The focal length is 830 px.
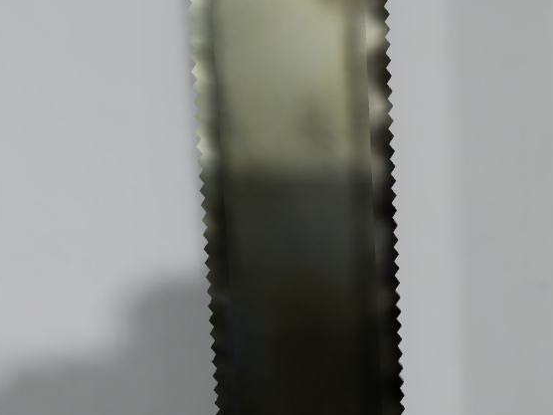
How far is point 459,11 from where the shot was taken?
5.59 inches

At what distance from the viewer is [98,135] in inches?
5.82

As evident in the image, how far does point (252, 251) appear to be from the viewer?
0.266ft

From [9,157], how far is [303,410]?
88 mm

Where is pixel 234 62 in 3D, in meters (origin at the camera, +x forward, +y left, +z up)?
(0.078, 0.004, 0.014)

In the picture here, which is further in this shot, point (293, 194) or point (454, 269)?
point (454, 269)

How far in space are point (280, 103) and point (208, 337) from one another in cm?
8.4

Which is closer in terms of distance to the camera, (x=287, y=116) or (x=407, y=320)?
(x=287, y=116)

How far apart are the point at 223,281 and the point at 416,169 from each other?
7.3 cm

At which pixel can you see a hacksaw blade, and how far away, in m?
(311, 39), 0.078 m

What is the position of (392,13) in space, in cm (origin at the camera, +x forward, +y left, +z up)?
(14.2, -2.0, 3.3)

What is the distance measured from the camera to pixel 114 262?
152 millimetres

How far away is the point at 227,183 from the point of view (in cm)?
8.0

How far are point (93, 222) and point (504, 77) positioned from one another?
77 millimetres

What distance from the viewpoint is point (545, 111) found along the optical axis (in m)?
0.145

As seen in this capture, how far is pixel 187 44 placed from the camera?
0.144 metres

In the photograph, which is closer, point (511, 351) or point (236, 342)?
point (236, 342)

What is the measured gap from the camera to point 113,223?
0.151m
